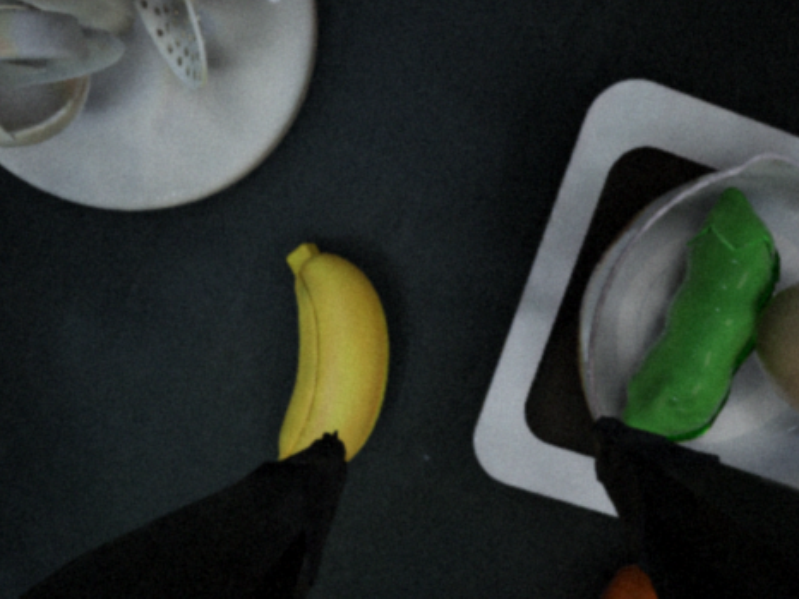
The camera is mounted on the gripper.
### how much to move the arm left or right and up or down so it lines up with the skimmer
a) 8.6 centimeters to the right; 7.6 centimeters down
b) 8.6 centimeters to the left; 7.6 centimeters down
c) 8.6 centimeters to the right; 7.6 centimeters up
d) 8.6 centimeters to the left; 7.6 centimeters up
d)

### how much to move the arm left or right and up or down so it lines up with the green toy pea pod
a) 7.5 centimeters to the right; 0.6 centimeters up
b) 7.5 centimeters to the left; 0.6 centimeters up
a)

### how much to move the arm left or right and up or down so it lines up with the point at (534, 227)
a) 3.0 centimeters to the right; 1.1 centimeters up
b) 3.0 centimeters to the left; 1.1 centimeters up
a)

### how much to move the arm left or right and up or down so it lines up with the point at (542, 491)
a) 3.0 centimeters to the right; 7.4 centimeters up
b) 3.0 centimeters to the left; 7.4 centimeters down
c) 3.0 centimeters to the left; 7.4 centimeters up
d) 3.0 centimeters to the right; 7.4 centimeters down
d)

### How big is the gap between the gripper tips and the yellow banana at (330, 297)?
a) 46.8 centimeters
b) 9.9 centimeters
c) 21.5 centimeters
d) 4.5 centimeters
b)

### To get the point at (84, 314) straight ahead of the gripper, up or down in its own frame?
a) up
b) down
b)

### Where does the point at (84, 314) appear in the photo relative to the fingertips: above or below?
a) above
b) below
a)

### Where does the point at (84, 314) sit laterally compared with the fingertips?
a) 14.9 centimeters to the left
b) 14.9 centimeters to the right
a)

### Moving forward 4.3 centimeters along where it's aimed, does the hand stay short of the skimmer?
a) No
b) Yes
b)

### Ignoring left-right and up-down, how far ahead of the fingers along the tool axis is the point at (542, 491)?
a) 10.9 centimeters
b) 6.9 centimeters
b)

